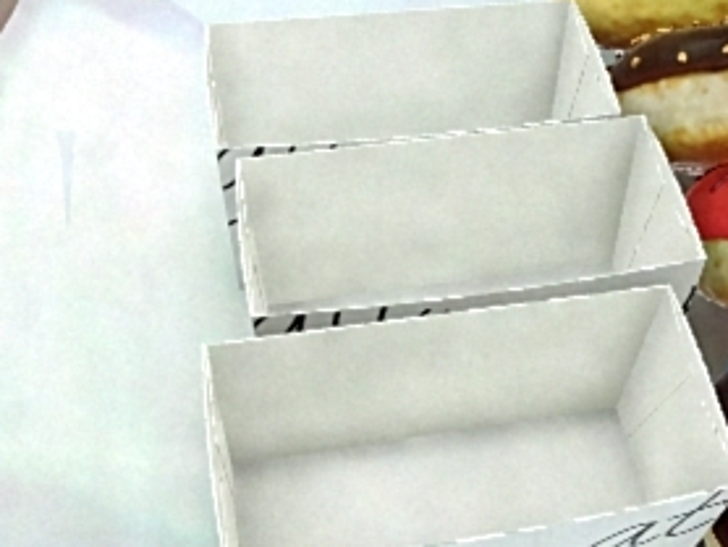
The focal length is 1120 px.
- camera depth of the spot at (527, 153): 295 mm
- the paper donut holder seen at (556, 469) distance to camera: 289 mm
- the spot at (684, 475) z-depth: 256 mm
